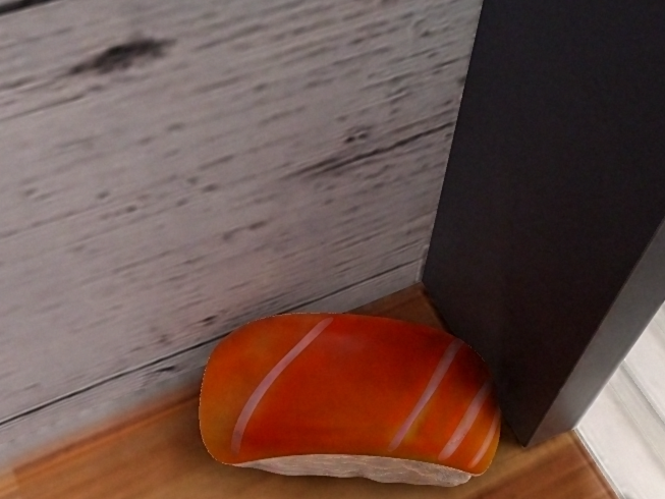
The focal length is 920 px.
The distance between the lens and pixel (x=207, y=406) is 19.2 cm.
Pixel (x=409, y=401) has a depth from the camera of 18.1 cm.
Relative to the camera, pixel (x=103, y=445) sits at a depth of 20.4 cm.
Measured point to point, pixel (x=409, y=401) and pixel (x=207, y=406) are 4.2 cm apart.
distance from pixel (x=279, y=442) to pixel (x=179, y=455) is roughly 3.2 cm
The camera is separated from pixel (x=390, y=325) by 19.0 cm.
